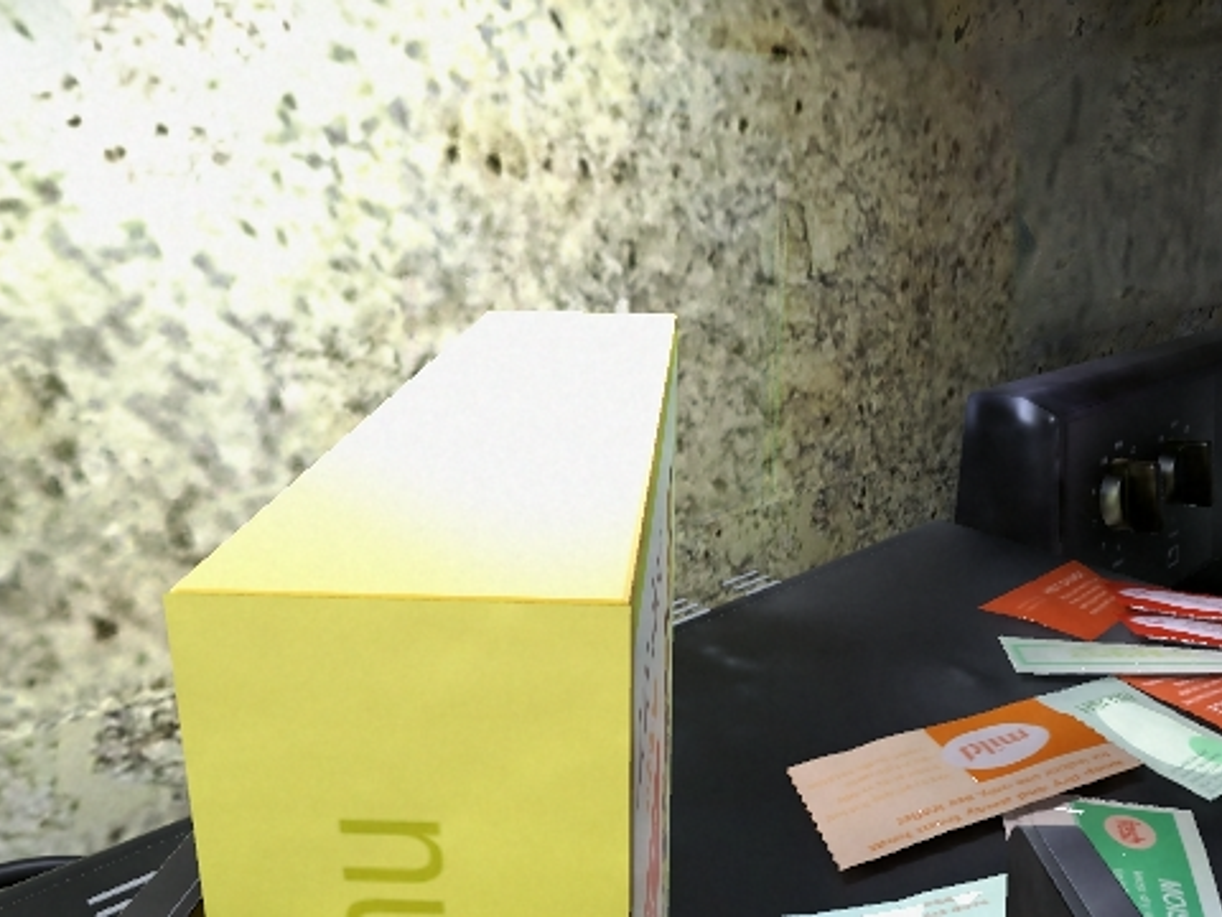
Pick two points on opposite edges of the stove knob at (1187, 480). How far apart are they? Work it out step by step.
Physical size ~ 4.1 cm
Opposite edges: (1187, 438), (1187, 503)
Size in pixels = 503 - 438 = 65 px
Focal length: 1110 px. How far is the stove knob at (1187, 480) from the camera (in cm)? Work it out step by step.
Distance = focal length * physical size / size in pixels = 1110 * 4.1 / 65 = 70.0 cm
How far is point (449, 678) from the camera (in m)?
0.09
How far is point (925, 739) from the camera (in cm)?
36.8
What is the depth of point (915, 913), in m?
0.29
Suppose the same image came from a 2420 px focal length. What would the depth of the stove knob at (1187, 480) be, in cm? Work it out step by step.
Distance = focal length * physical size / size in pixels = 2420 * 4.1 / 65 = 152.6 cm
